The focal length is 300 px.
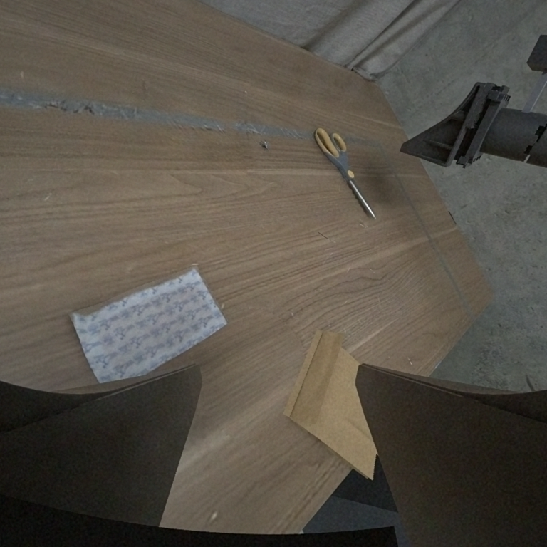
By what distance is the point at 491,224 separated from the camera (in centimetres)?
79.9

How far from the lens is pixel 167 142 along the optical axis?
353mm

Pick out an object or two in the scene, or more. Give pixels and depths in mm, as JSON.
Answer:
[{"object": "scissors", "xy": [340, 159], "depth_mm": 562}, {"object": "white rectangular packet", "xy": [134, 329], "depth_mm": 253}]

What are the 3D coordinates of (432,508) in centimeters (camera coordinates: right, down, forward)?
(3.7, 5.5, 6.9)

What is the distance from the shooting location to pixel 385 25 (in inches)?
28.59

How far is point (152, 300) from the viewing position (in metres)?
0.270

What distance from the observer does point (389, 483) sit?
0.092 m

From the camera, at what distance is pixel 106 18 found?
370 mm

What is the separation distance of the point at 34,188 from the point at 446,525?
12.98 inches

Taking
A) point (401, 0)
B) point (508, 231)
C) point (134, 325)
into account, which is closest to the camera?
point (134, 325)

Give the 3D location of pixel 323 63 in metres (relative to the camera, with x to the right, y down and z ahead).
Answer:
(0.121, -0.513, 0.724)

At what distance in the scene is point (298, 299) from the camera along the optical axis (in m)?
0.381

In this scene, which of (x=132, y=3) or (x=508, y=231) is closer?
(x=132, y=3)

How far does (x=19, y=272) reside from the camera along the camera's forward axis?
224 millimetres

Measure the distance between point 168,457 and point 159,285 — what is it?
0.690ft

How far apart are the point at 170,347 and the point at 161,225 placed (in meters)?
0.126

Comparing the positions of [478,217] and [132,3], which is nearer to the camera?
[132,3]

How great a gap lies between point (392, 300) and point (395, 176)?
1.219ft
